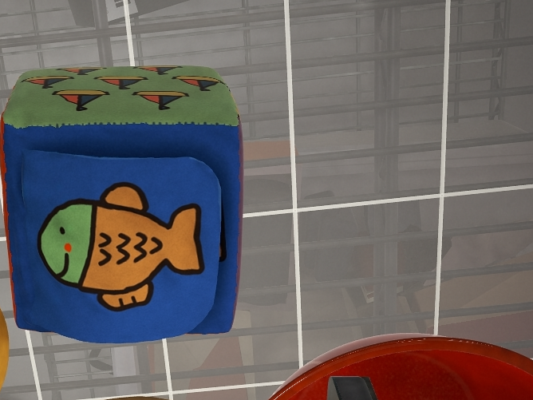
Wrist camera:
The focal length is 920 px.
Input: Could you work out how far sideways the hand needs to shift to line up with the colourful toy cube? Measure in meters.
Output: Left: 0.011 m
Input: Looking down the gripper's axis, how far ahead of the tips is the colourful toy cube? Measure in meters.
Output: 0.103 m
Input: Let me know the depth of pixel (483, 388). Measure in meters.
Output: 0.411 m
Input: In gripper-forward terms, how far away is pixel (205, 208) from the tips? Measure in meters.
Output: 0.103 m
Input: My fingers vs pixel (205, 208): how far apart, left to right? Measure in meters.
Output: Right: 0.026 m
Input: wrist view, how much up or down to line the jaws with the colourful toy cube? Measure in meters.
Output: Up: 0.008 m
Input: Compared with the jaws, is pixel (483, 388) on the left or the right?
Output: Right
